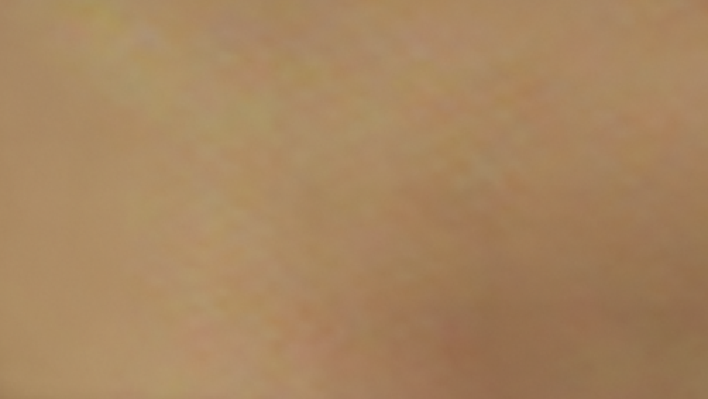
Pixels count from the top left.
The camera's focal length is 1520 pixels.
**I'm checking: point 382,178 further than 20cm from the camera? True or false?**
false

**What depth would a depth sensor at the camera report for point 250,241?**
Looks like 8.8cm.

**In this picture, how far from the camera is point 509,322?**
Depth: 8.7cm.

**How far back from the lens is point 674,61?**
I'd say 8.3cm.

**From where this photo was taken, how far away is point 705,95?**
About 8.3cm from the camera.

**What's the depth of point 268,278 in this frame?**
The camera is 8.8cm from point 268,278.

